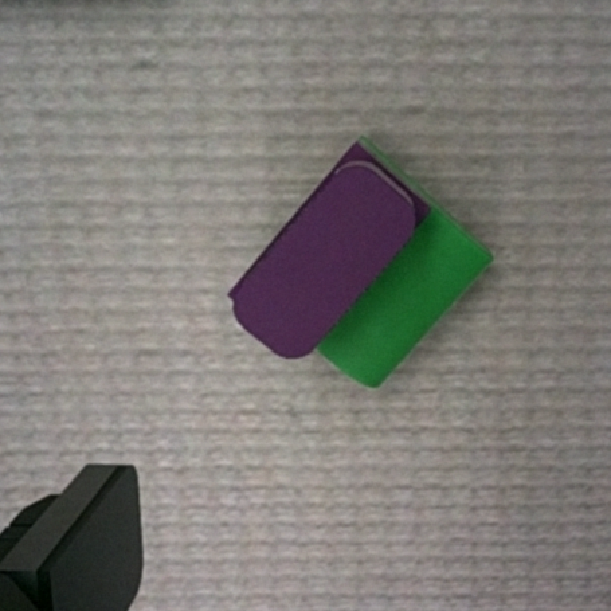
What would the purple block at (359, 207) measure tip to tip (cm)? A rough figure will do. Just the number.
7
